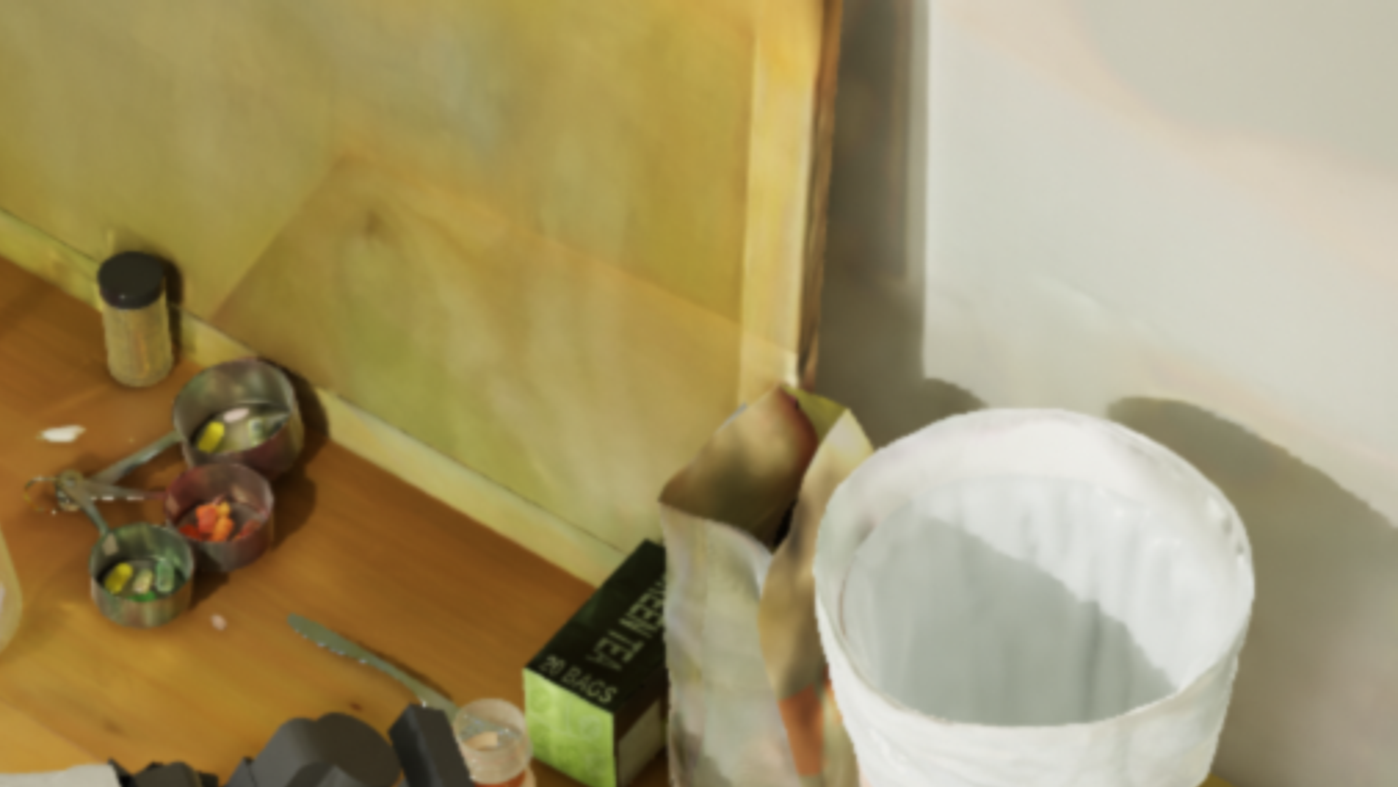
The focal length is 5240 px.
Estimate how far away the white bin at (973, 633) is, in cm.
299.8
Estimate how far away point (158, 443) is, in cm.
343.8
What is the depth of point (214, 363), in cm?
351.6
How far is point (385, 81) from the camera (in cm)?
322.9
